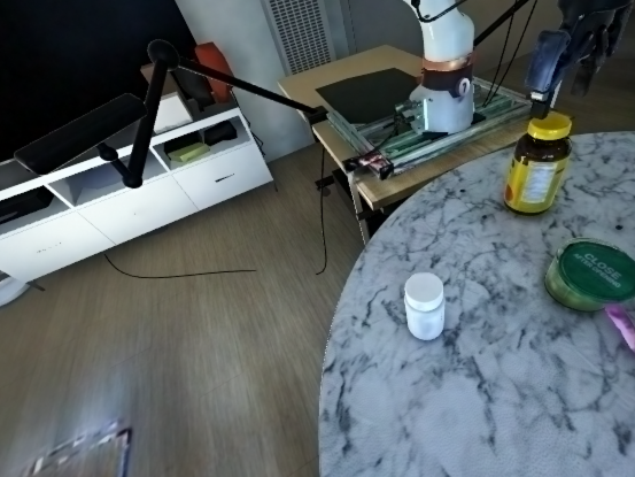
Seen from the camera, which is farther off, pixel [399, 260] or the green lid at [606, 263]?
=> Pixel [399, 260]
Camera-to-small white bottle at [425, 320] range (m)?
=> 0.333 meters
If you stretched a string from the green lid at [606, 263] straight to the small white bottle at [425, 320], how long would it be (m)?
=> 0.238 meters
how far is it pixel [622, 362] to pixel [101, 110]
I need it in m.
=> 0.780 meters
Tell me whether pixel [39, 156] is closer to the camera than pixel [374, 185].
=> Yes
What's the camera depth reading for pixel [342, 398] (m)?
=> 0.363 meters
